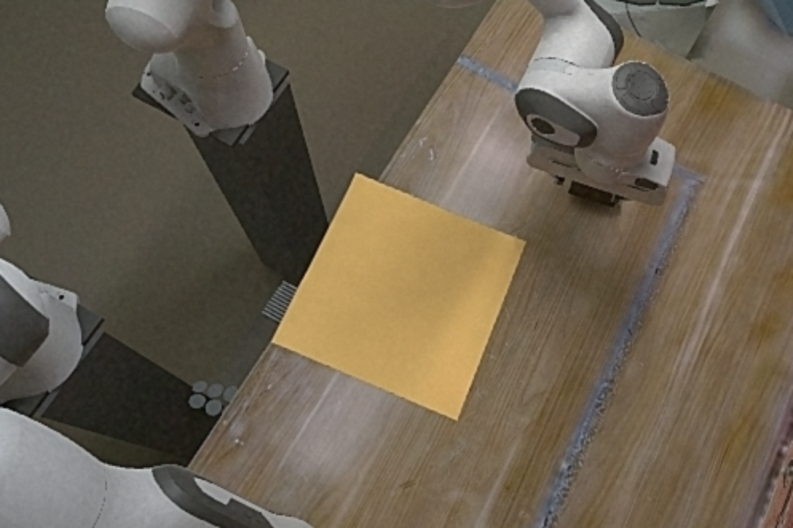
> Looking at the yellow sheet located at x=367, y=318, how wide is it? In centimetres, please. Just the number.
30
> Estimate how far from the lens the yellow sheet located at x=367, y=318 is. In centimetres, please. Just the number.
118
